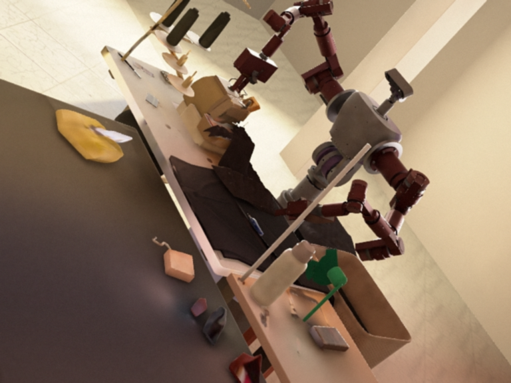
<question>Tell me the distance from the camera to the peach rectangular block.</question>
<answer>2.6 meters.</answer>
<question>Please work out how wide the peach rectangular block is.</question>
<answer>0.1 meters.</answer>
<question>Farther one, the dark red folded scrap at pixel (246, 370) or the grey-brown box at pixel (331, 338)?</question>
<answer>The grey-brown box.</answer>
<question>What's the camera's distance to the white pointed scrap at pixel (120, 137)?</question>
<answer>2.9 meters.</answer>
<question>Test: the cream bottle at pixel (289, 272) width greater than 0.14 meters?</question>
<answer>No.</answer>
